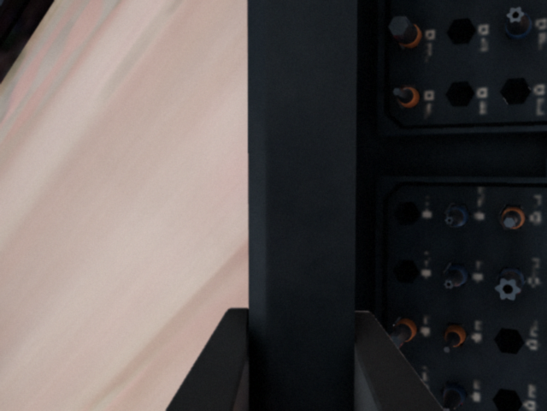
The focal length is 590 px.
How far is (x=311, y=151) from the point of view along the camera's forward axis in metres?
0.098

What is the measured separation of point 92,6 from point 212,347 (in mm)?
199

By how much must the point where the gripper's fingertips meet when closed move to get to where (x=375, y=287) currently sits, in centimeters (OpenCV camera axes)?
(2.7, 0.1, 7.1)

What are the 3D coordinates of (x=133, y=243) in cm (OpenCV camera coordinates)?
(-5.9, 1.6, 24.8)

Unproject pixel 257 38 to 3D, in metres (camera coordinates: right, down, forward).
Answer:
(-0.003, -0.028, 0.098)

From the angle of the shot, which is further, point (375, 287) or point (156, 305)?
point (156, 305)

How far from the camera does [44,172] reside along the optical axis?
0.268 m

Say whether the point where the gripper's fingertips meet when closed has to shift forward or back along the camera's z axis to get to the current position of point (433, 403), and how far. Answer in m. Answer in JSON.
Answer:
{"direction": "back", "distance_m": 0.027}

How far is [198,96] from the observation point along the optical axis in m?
0.230

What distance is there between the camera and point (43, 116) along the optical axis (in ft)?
0.873

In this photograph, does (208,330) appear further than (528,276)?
Yes

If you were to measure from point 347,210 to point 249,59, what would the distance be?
0.030 metres

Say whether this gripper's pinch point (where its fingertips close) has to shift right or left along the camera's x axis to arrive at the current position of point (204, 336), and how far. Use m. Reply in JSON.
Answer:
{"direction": "left", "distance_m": 0.033}

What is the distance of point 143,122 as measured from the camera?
0.242 m

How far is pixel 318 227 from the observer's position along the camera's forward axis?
0.099 metres

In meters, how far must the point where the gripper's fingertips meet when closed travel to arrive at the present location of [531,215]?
0.088

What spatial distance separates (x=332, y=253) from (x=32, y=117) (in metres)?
0.213

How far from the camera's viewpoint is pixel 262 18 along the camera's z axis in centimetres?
9.7

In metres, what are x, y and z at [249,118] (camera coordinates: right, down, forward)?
(-0.004, -0.015, 0.100)

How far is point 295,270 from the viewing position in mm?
99

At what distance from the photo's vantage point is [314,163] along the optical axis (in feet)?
0.322

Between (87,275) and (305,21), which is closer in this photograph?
(305,21)

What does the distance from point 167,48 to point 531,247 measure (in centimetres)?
15.4

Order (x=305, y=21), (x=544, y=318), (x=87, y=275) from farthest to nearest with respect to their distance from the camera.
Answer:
(x=87, y=275) → (x=544, y=318) → (x=305, y=21)

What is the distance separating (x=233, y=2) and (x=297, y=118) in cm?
13.9

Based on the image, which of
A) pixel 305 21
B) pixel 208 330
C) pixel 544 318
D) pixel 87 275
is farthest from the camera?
pixel 87 275
